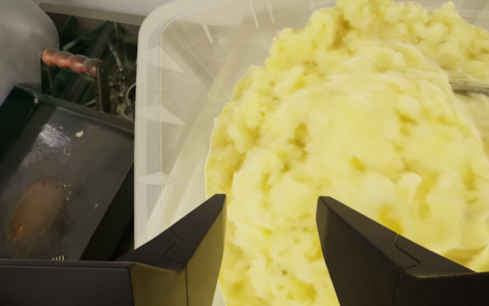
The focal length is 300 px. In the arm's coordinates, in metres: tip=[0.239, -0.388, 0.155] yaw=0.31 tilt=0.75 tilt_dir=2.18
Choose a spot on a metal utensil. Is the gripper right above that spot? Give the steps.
Metal utensil: pixel (457, 81)
Spot straight below the gripper: (296, 234)
Gap right in the image: about 0.106 m
Gap up in the image: about 0.092 m
Image right, in the arm's axes = (cos(yaw), sin(yaw)) = (cos(0.31), sin(0.31)) = (0.952, 0.305)
Image up, in the arm's axes = (-sin(yaw), cos(yaw)) = (-0.305, 0.952)
Move = gap right * image right + gap up * image up = 0.106 * (0.952, 0.305) + 0.092 * (-0.305, 0.952) = (0.073, 0.120) m
Target = tip + move = (0.239, -0.388) + (0.073, 0.120) = (0.312, -0.268) m
Distance to move = sqrt(0.073^2 + 0.120^2) = 0.140 m
Lined up (within 0.02 m)? 0.140 >= 0.02, so no
